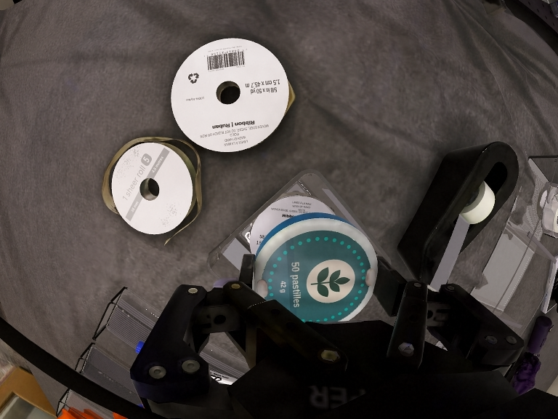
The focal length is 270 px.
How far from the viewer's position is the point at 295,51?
0.703ft

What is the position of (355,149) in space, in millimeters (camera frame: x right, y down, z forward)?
(71, -56, 236)

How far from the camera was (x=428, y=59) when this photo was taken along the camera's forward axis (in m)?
0.215

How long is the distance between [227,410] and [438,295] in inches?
4.47

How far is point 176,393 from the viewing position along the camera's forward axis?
5.8 cm

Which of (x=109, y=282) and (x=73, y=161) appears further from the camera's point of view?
(x=109, y=282)

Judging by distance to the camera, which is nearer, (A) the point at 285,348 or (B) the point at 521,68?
(A) the point at 285,348

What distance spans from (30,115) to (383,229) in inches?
16.86

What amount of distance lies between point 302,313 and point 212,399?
10.2 centimetres

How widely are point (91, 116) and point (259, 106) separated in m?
0.178

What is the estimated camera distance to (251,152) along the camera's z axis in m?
0.233

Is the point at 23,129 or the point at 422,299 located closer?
the point at 422,299

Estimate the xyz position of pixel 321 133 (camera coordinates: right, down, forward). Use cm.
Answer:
(3.8, -6.9, 23.2)

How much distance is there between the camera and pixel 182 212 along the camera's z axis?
0.726 feet

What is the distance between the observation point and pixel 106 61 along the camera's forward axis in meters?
0.203

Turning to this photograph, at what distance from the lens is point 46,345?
0.276 meters

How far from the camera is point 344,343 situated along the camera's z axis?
8.2 centimetres
